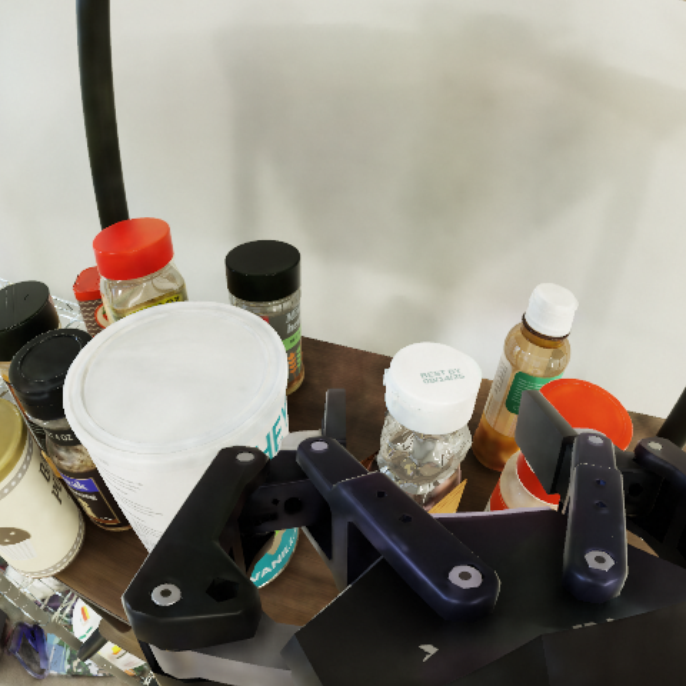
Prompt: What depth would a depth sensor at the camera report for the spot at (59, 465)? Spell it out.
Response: twenty-three centimetres

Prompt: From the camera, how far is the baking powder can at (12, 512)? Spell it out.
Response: twenty centimetres

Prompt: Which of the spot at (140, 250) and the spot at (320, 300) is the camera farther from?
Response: the spot at (320, 300)

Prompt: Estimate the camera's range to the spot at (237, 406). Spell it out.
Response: eighteen centimetres

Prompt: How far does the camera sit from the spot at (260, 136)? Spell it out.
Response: forty-six centimetres

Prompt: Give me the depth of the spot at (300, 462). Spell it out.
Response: eleven centimetres

